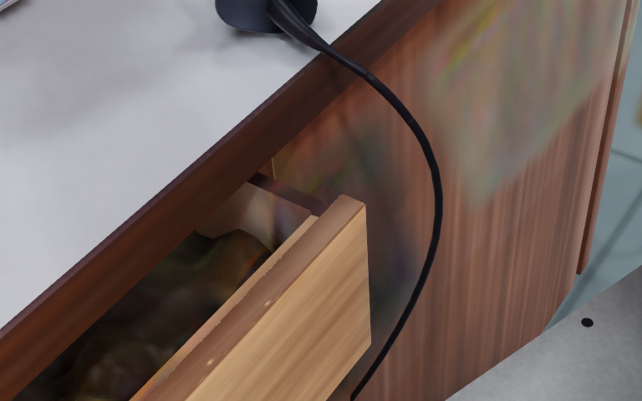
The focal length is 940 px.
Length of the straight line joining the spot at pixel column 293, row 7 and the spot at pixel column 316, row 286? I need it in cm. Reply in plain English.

The segment joining the spot at pixel column 293, row 7 and the spot at pixel column 316, row 286 has a length of 15.1 cm.

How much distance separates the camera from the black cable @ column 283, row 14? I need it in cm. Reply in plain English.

By my estimate, the black cable @ column 283, row 14 is 50.3 cm from the camera.

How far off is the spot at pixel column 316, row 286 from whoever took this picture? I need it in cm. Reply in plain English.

From where the picture was taken, the spot at pixel column 316, row 286 is about 49.1 cm away.

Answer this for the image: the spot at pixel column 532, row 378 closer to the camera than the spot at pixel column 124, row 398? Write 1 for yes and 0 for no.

0

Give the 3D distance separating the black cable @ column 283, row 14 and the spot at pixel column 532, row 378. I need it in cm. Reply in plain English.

The direct distance between the black cable @ column 283, row 14 and the spot at pixel column 532, row 378 works out to 37.8 cm.

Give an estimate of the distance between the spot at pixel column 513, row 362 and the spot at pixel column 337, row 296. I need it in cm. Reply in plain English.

Taking depth into account, the spot at pixel column 513, row 362 and the spot at pixel column 337, row 296 are 27.7 cm apart.

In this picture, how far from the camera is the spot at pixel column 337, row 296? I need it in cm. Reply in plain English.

The spot at pixel column 337, row 296 appears at a camera distance of 51.8 cm.

